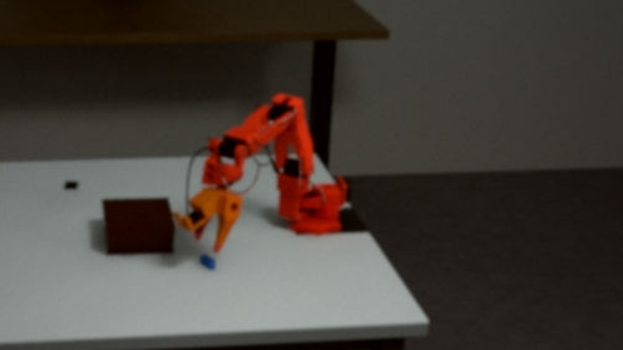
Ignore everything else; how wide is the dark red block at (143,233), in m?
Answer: 0.12 metres
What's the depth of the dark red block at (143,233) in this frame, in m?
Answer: 2.05 metres
